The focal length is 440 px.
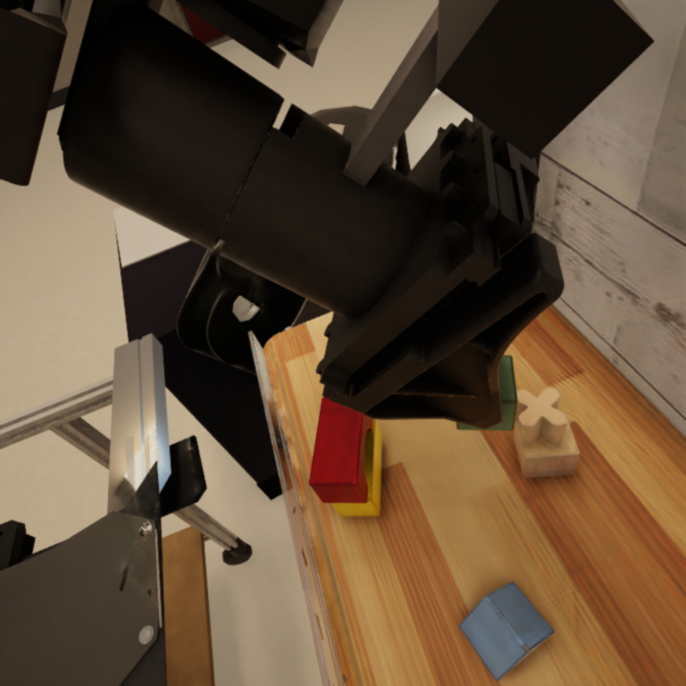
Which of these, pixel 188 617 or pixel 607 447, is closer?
pixel 607 447

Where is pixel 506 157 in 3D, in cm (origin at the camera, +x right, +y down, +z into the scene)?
(5.6, -6.3, 15.2)

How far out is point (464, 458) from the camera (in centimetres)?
30.7

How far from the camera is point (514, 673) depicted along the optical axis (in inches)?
8.99

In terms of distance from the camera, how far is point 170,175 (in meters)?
0.127

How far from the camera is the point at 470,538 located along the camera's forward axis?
0.274 meters

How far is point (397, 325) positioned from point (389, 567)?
0.192 meters

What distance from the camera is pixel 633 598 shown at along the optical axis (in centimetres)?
23.6

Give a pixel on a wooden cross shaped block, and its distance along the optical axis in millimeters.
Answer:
(546,424), 258 millimeters

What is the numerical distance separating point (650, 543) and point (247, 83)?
11.82 inches

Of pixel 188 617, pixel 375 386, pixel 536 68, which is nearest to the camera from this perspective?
pixel 536 68

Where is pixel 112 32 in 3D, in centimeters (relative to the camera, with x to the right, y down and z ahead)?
(-6.0, -8.1, 11.6)

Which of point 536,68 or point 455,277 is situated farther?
point 455,277

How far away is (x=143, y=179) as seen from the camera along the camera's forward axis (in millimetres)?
128

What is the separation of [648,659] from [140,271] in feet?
2.279

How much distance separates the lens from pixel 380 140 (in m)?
0.128

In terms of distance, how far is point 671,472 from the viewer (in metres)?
0.270

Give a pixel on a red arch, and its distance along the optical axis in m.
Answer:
(339, 479), 0.256 m

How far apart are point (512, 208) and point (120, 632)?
0.311m
